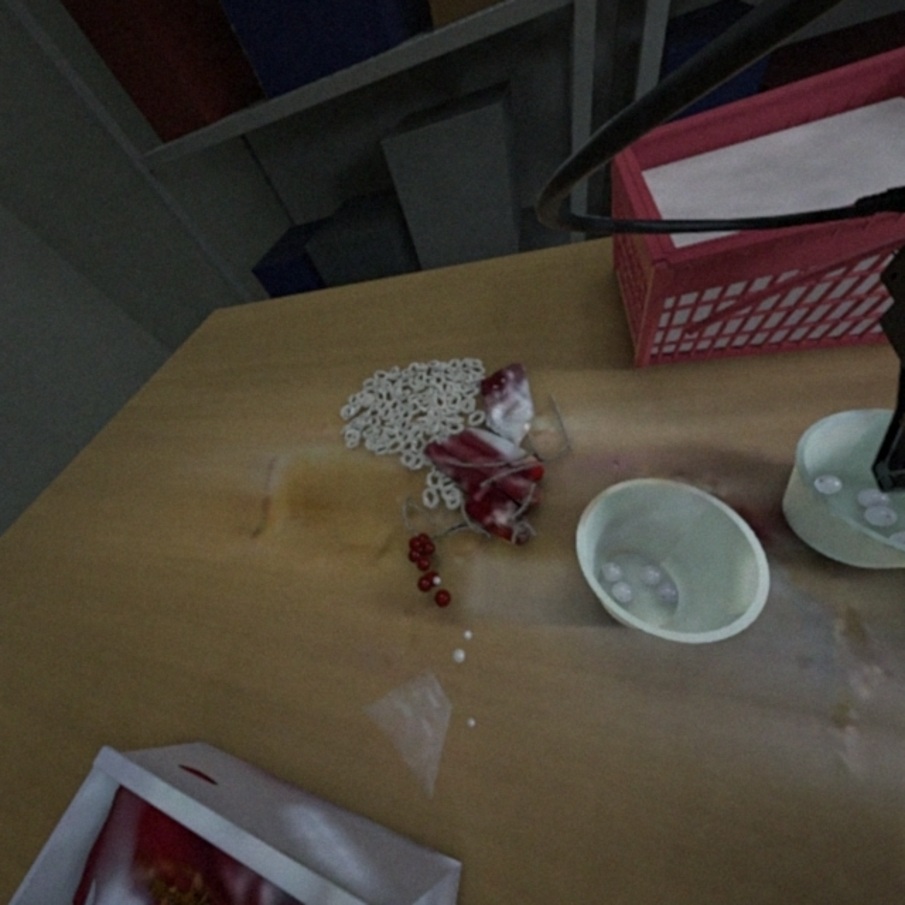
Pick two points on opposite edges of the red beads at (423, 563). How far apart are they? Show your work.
True size ≈ 4.2 cm
Endpoints: (420, 533), (426, 592)
Size in pixels = √((426 − 420)² + (592 − 533)²) = 59 px
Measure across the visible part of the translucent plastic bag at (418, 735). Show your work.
True size ≈ 3.6 cm
Endpoints: (399, 751), (450, 711)
Size in pixels = √((450 − 399)² + (751 − 711)²) = 65 px
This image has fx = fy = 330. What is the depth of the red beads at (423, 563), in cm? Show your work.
Distance = focal length × true size ÷ size in pixels = 330 × 4.2 ÷ 59 = 23.5 cm
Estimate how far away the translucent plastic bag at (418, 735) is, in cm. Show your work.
Distance = focal length × true size ÷ size in pixels = 330 × 3.6 ÷ 65 = 18.3 cm
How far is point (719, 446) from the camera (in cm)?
24.6
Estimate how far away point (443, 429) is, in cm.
31.7
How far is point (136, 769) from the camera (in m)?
0.163
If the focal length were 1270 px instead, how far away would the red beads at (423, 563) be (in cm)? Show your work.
Distance = focal length × true size ÷ size in pixels = 1270 × 4.2 ÷ 59 = 90.4 cm
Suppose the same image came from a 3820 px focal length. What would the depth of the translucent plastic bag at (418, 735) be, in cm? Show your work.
Distance = focal length × true size ÷ size in pixels = 3820 × 3.6 ÷ 65 = 211.6 cm
